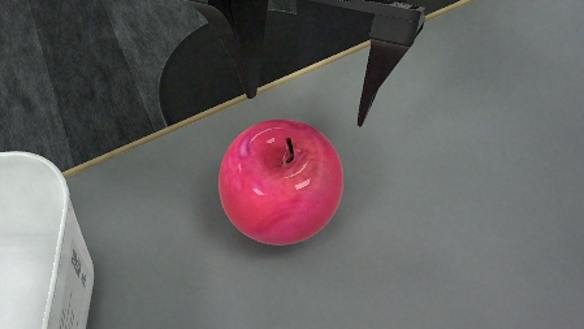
Width across the red apple at (290,200), please.
A: 34.3 centimeters
B: 16.4 centimeters
C: 7.8 centimeters
C

Looking at this photo, what's the depth of the red apple at (290,200)?
A: 46.4 centimeters
B: 33.1 centimeters
C: 65.0 centimeters
B

